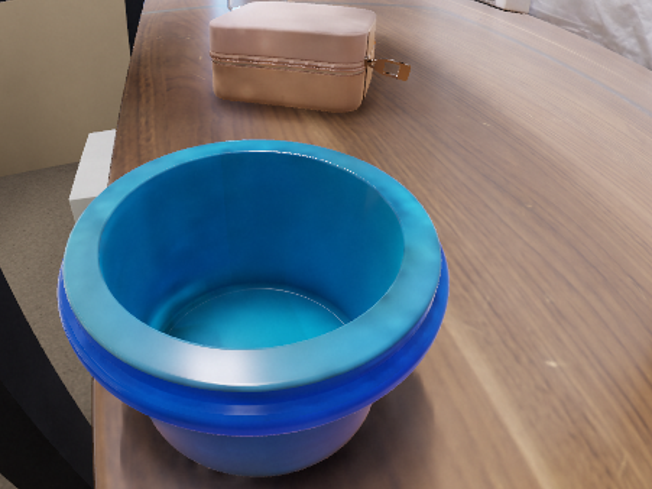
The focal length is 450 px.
* **foreground pick, the pink square box located at (x=298, y=39) vs the white power strip box located at (x=522, y=2):** The pink square box.
* **nearest pick (the spot at pixel (x=204, y=308), the blue bowl located at (x=230, y=353)):** The blue bowl located at (x=230, y=353).
* **distance from camera to the spot at pixel (x=113, y=317):** 6.6 centimetres.
* **depth reading for the spot at pixel (x=114, y=106):** 180.7 centimetres.
* **camera depth of the spot at pixel (x=519, y=414):** 11.5 centimetres.
* **estimated 3D distance, the pink square box located at (x=298, y=39) to the spot at pixel (x=113, y=317):** 21.3 centimetres.
* **distance camera to the spot at pixel (x=122, y=330):** 6.5 centimetres.
